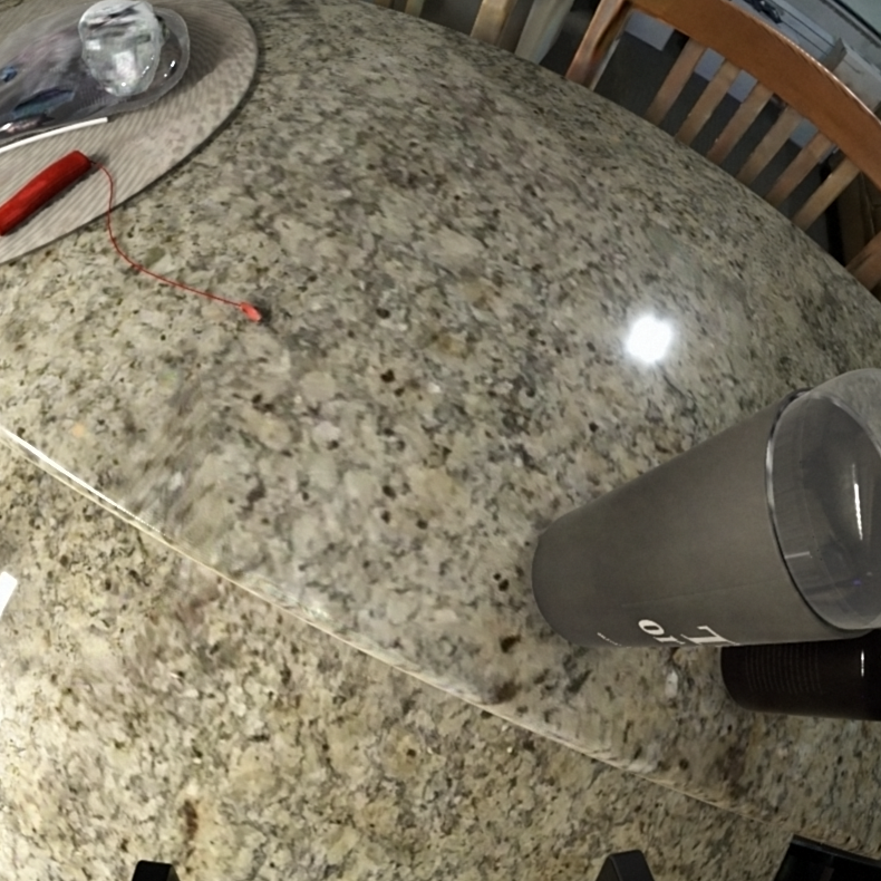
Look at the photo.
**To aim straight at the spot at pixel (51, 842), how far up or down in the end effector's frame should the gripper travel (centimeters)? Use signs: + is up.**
-22.4

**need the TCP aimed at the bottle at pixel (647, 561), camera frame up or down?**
up

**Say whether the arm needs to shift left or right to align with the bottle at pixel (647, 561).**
right

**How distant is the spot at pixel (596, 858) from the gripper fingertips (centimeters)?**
35.3

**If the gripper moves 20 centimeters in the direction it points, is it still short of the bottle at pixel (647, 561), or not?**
no

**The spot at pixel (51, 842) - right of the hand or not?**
no

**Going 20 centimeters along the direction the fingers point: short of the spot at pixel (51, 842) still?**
no

